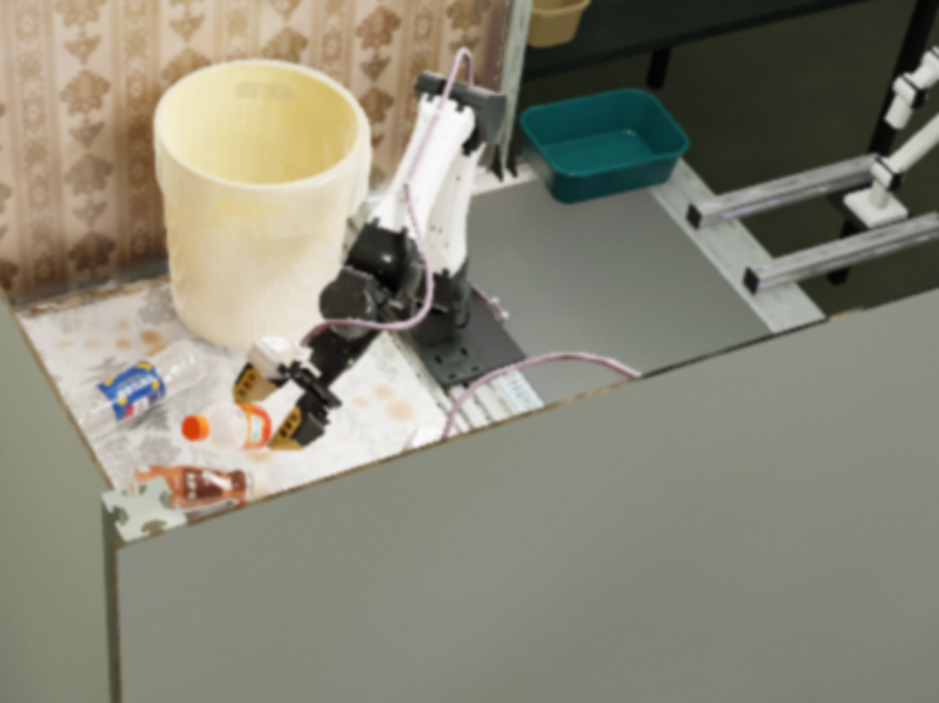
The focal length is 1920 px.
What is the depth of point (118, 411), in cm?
243.0
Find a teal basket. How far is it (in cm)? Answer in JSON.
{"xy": [598, 158], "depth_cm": 294.0}
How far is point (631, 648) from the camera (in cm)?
150.6
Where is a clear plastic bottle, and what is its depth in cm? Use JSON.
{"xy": [229, 420], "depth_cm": 216.5}
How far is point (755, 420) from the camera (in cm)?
135.7
